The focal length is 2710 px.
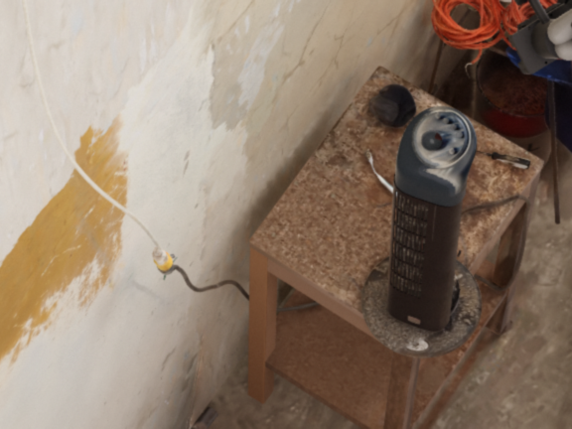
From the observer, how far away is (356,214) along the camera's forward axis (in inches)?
185.86

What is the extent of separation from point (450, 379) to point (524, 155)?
2.247 feet

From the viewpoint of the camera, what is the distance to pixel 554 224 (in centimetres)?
546.6

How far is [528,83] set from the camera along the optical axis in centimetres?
548.4

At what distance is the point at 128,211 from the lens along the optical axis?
4.009 meters

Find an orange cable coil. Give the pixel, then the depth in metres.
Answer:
(463, 42), 5.044 metres

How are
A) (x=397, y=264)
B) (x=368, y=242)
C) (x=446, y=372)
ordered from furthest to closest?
(x=446, y=372), (x=368, y=242), (x=397, y=264)

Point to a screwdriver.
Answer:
(515, 161)

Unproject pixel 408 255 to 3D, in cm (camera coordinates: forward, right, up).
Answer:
(438.6, 19.8, -6.7)

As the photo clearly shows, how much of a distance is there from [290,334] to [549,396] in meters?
0.548

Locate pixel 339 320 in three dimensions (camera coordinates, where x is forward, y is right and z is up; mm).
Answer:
(5140, 101, -200)

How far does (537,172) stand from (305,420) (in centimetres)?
79.1

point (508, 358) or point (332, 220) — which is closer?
point (332, 220)

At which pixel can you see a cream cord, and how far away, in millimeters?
(160, 257), 4249 millimeters

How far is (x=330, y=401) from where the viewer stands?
506.3 cm

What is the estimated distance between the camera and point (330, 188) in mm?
4743

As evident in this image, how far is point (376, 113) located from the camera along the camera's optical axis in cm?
479.2

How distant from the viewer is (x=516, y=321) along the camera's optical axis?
5367 mm

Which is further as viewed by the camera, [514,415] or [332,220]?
[514,415]

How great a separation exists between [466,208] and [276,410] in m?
0.745

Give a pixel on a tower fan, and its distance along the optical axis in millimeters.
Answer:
[418, 315], 4544 millimeters
